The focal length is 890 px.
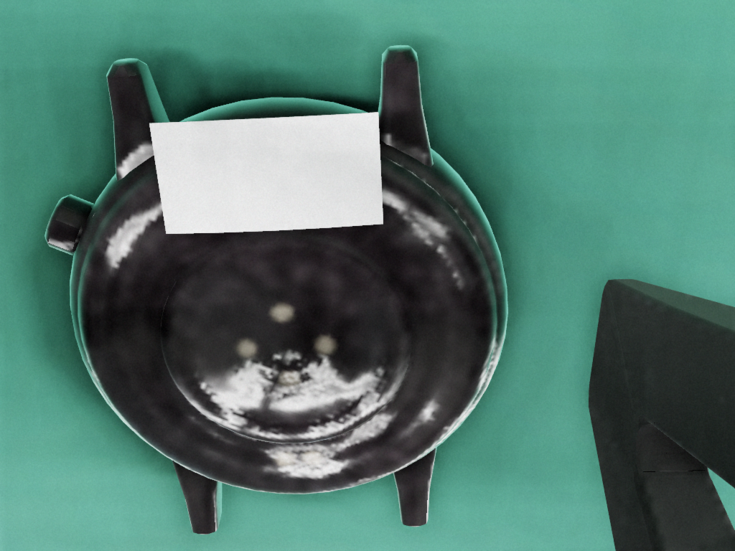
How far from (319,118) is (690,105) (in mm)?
38

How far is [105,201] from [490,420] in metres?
0.05

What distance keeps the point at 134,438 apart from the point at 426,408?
39mm

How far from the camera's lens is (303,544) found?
0.382ft

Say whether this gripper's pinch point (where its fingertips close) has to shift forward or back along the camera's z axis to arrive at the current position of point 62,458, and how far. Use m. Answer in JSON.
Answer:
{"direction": "forward", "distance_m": 0.023}

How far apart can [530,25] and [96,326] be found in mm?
51

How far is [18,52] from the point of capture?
86mm

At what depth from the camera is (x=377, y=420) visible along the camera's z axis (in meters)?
0.09

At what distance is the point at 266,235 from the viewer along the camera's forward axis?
0.08 meters

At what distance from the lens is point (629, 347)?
74 millimetres

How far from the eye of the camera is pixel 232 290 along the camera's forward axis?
84 millimetres

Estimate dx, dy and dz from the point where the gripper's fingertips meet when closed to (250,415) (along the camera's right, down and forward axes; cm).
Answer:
(-0.3, 0.7, 0.5)

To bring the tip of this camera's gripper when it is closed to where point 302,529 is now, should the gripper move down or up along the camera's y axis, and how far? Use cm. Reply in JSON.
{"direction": "down", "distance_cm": 2.6}

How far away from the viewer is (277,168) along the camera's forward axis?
7.9 cm

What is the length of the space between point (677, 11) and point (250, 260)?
1.85 inches

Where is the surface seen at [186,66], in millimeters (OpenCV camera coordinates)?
(-18, -21, 87)

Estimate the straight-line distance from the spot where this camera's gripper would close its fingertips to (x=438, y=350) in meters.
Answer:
0.02

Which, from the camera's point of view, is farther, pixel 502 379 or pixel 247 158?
pixel 502 379

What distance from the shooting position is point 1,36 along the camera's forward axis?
0.09m

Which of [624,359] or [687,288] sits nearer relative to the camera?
[624,359]

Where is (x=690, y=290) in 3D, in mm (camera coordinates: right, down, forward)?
(36, 2, 99)

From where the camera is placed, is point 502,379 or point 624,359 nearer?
point 624,359

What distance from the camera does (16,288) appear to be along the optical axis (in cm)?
9.8

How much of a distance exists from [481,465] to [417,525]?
13mm

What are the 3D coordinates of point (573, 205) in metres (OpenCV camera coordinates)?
(0.022, -0.007, 0.094)
